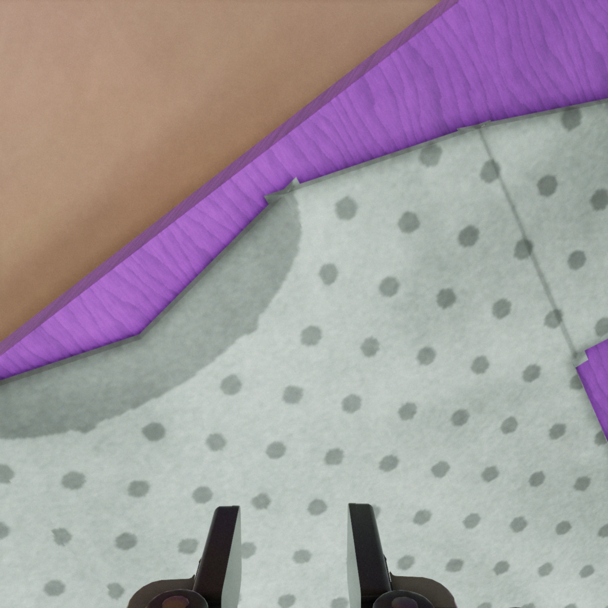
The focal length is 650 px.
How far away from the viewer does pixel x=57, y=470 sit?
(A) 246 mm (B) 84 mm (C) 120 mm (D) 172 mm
A
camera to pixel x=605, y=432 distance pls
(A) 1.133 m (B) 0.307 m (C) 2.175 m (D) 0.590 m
B
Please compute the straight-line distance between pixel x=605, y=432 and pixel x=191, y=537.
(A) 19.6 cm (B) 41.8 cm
A
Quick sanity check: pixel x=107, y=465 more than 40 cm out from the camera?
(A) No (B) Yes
A
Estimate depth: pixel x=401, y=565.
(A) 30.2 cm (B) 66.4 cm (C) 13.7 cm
A
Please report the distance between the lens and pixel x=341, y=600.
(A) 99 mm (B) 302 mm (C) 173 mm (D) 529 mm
B
